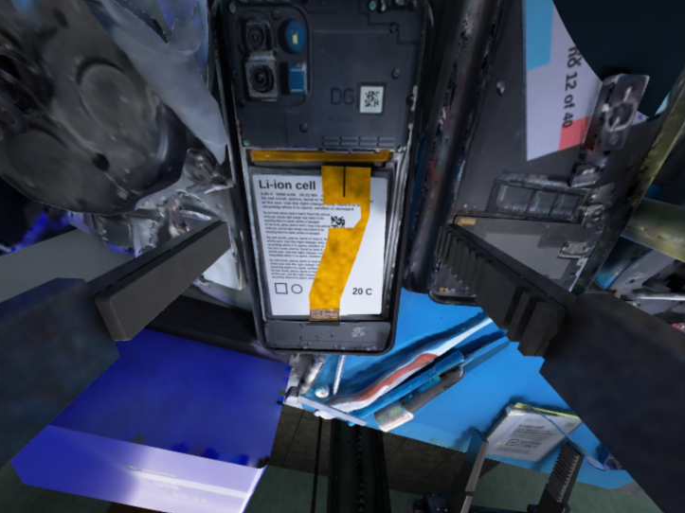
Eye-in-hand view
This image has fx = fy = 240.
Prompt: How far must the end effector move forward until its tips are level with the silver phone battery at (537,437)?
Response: Still 0.046 meters.

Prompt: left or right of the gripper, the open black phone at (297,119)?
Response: Left, judging by the image.

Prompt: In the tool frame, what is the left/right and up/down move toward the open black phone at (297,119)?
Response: In the end effector's frame, pointing the fingers straight at the open black phone at (297,119) calls for a shift of 0.015 meters to the left and 0.043 meters up.

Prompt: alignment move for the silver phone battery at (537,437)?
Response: Move the gripper 0.185 meters to the right and 0.207 meters down.

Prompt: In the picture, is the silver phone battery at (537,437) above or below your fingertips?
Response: The silver phone battery at (537,437) appears below the fingertips in the picture.

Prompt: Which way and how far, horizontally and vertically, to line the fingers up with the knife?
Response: Translate 0.103 meters to the right and 0.106 meters down.

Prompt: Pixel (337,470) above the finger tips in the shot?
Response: No.

